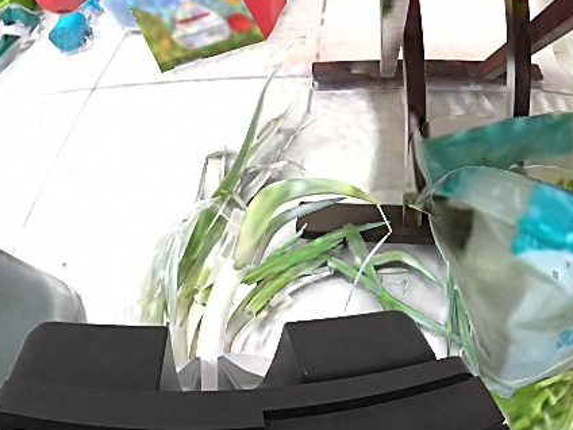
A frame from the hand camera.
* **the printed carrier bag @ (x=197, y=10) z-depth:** 48.4 cm.
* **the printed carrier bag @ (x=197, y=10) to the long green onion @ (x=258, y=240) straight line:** 46.6 cm.
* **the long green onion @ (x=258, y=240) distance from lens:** 15.5 cm.
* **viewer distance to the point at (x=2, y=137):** 60.0 cm.
